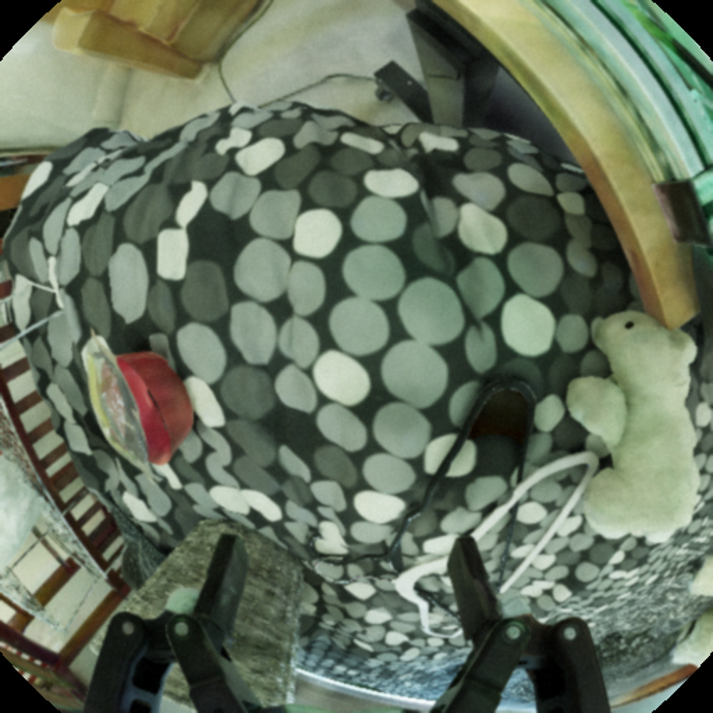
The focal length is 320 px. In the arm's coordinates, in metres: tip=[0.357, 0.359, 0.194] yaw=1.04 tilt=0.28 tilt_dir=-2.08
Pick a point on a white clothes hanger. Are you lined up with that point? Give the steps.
White clothes hanger: at (592, 463)
Where the gripper would land: (398, 396)
Gap right in the picture ≈ 0.165 m
Gap up in the picture ≈ -0.044 m
Picture right, in the arm's axes = (cos(yaw), sin(yaw)) = (cos(1.04), sin(1.04)) = (0.506, 0.862)
Picture up, in the arm's axes = (-sin(yaw), cos(yaw)) = (-0.862, 0.506)
Move = gap right × picture right + gap up × picture up = 0.165 × (0.506, 0.862) + (-0.044) × (-0.862, 0.506) = (0.121, 0.120) m
Goal = tip + move = (0.357, 0.359) + (0.121, 0.120) = (0.478, 0.479) m
Length of the move = √(0.121² + 0.120²) = 0.170 m
Lined up (within 0.02 m)? 0.170 ≥ 0.02, so no
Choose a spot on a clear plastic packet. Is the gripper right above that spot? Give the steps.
Clear plastic packet: at (119, 407)
Where the gripper would land: (398, 396)
Gap right in the picture ≈ -0.203 m
Gap up in the picture ≈ -0.006 m
Picture right, in the arm's axes = (cos(yaw), sin(yaw)) = (cos(1.04), sin(1.04)) = (0.506, 0.862)
Picture up, in the arm's axes = (-sin(yaw), cos(yaw)) = (-0.862, 0.506)
Move = gap right × picture right + gap up × picture up = -0.203 × (0.506, 0.862) + (-0.006) × (-0.862, 0.506) = (-0.098, -0.178) m
Goal = tip + move = (0.357, 0.359) + (-0.098, -0.178) = (0.259, 0.181) m
Length of the move = √((-0.098)² + (-0.178)²) = 0.203 m
Lined up (within 0.02 m)? 0.203 ≥ 0.02, so no
